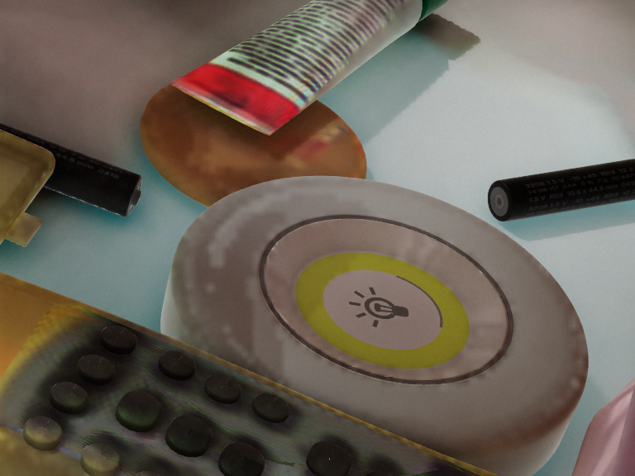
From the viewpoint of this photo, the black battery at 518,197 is 61.3 centimetres away.
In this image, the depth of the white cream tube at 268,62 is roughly 61.9 centimetres.
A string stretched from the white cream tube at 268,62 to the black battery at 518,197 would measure 6.9 centimetres.
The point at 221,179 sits 58.9 centimetres from the camera.
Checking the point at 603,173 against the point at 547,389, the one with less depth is the point at 547,389.
